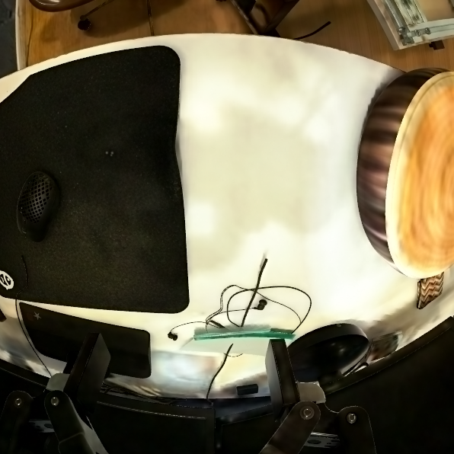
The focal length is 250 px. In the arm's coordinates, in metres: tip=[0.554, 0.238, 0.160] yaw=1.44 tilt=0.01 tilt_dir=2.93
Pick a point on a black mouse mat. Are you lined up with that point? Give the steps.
Black mouse mat: at (104, 206)
Going straight down, the gripper lands at: (200, 201)
Error right in the picture ≈ -0.134 m
Error up in the picture ≈ -0.002 m
Picture right, in the arm's axes = (cos(yaw), sin(yaw)) = (cos(1.44), sin(1.44)) = (0.130, 0.991)
Picture up, in the arm's axes = (-sin(yaw), cos(yaw)) = (-0.991, 0.130)
Move = error right · picture right + error up · picture up = -0.134 · (0.130, 0.991) + (-0.002) · (-0.991, 0.130) = (-0.015, -0.133) m
Goal = tip + move = (0.554, 0.238) + (-0.015, -0.133) = (0.539, 0.105) m
Length of the move = √((-0.015)² + (-0.133)²) = 0.134 m
Lined up (within 0.02 m)? 0.134 ≥ 0.02, so no
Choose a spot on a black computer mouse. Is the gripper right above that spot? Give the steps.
Black computer mouse: at (44, 191)
Going straight down, the gripper lands at: (200, 201)
Error right in the picture ≈ -0.216 m
Error up in the picture ≈ 0.034 m
Picture right, in the arm's axes = (cos(yaw), sin(yaw)) = (cos(1.44), sin(1.44)) = (0.130, 0.991)
Picture up, in the arm's axes = (-sin(yaw), cos(yaw)) = (-0.991, 0.130)
Move = error right · picture right + error up · picture up = -0.216 · (0.130, 0.991) + 0.034 · (-0.991, 0.130) = (-0.062, -0.210) m
Goal = tip + move = (0.554, 0.238) + (-0.062, -0.210) = (0.492, 0.028) m
Length of the move = √((-0.062)² + (-0.210)²) = 0.219 m
Lined up (within 0.02 m)? 0.219 ≥ 0.02, so no
